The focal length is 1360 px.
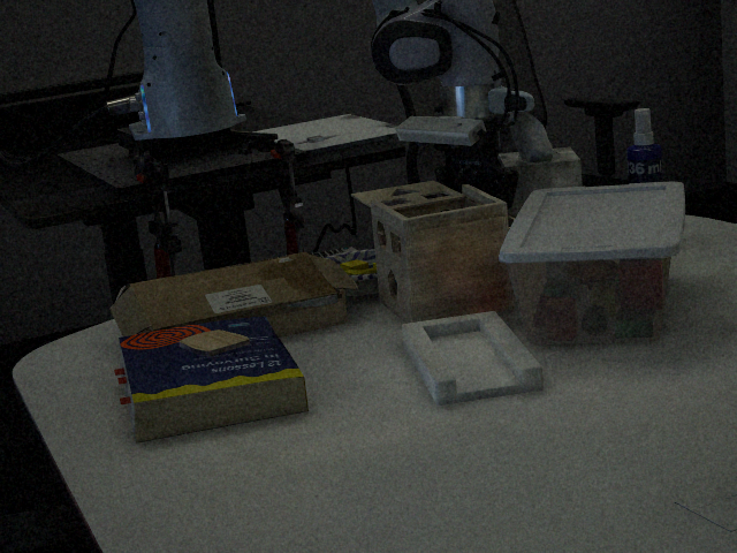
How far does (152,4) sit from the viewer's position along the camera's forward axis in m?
2.08

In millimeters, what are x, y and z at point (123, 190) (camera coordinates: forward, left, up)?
(2007, 362, 127)

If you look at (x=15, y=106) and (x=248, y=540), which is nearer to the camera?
(x=248, y=540)

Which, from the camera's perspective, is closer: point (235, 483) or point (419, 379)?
point (235, 483)

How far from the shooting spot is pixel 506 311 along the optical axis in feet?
5.70

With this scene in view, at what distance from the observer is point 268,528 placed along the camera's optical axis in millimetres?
1192

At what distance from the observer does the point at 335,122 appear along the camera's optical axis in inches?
94.56

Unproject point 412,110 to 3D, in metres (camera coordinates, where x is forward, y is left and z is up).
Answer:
(3.595, -0.118, 0.441)

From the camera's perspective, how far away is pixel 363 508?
121.1cm

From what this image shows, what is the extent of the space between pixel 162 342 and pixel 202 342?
0.199 feet

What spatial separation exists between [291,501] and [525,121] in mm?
907

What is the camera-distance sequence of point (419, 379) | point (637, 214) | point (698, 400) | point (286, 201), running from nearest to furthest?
point (698, 400)
point (419, 379)
point (637, 214)
point (286, 201)

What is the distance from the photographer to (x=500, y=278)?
1.73 metres

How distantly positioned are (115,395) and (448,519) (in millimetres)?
549

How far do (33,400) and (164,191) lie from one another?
0.47 metres

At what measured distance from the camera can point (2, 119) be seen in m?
2.55

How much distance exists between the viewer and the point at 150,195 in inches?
78.24
